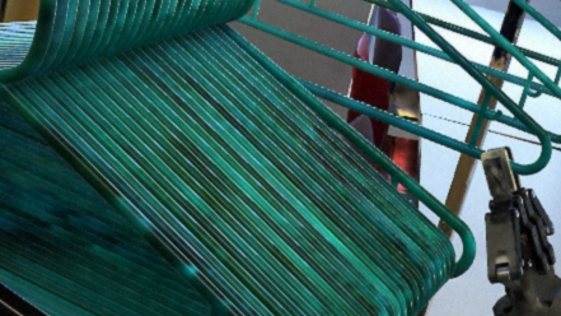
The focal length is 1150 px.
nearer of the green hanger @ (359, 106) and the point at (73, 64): point at (73, 64)
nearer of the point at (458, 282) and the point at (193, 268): point at (193, 268)
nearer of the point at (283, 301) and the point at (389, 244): point at (283, 301)
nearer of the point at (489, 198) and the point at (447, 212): point at (447, 212)
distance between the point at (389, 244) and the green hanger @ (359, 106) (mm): 302
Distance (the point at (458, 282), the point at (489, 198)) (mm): 494
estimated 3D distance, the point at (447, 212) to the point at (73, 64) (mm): 264
